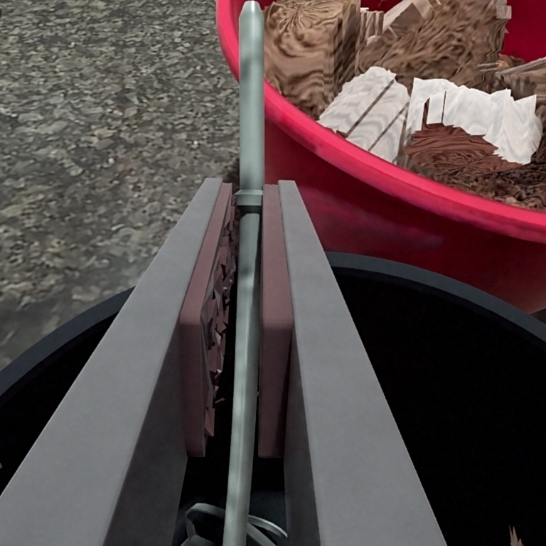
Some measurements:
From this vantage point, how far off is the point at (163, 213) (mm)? 355 millimetres
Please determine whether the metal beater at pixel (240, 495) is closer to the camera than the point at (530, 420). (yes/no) yes
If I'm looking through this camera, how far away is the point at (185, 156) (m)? 0.389 metres
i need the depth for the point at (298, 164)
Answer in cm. 21.3 centimetres
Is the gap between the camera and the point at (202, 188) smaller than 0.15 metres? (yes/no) yes
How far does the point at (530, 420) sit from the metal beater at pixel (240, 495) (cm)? 9.8 centimetres
